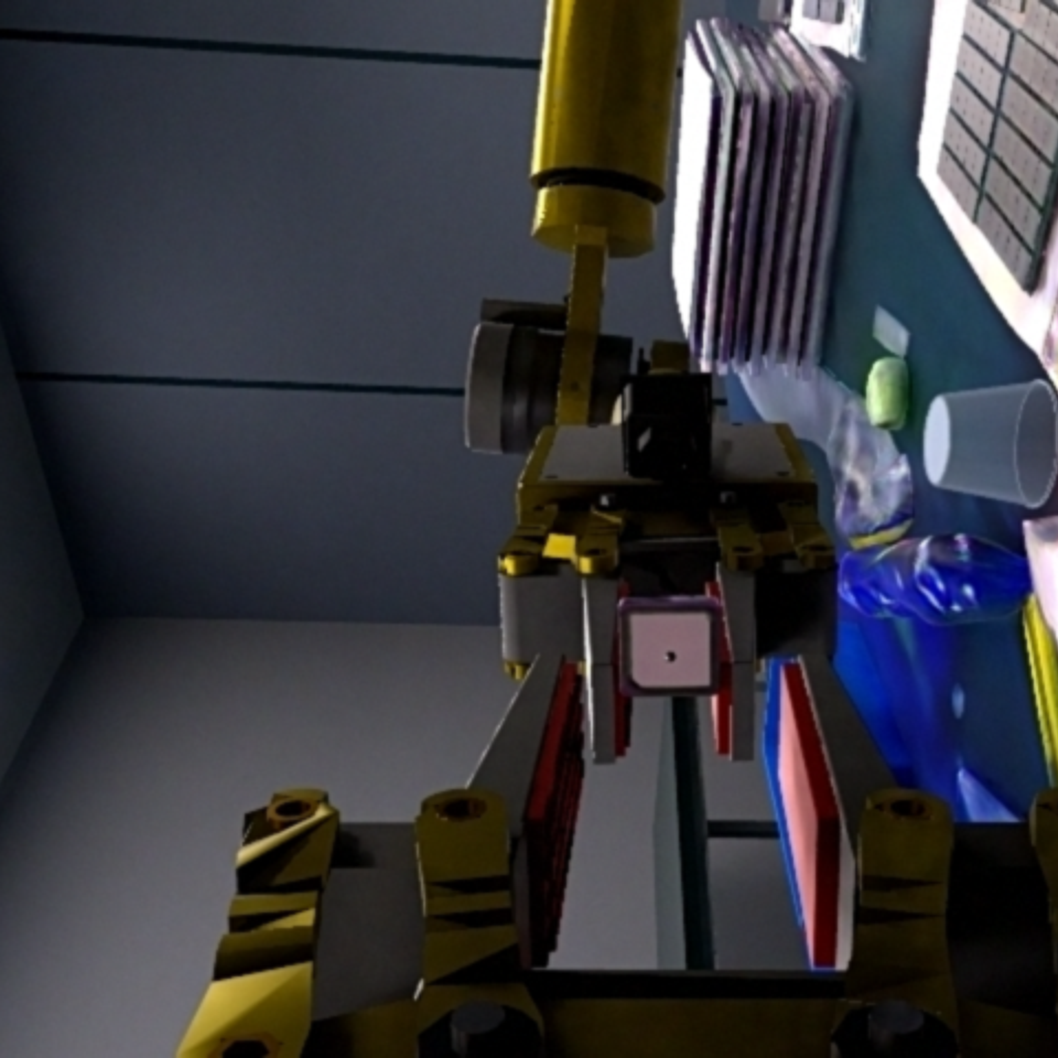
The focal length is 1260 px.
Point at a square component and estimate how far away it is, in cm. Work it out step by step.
Position in the image: (688, 649)
Edge pixels: (619, 646), (720, 646)
Apparent span = 720 − 619 = 101 px
Real span ≈ 2.1 cm
Distance from the camera = focal length × real span ÷ apparent span = 1260 × 2.1 ÷ 101 = 26.2 cm
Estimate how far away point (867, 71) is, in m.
1.213
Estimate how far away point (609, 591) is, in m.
0.308
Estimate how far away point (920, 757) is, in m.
0.955
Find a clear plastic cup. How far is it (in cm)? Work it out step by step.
Position in the image: (990, 428)
Edge pixels: (991, 387), (991, 497)
Apparent span = 497 − 387 = 110 px
Real span ≈ 6.2 cm
Distance from the camera = focal length × real span ÷ apparent span = 1260 × 6.2 ÷ 110 = 71.0 cm
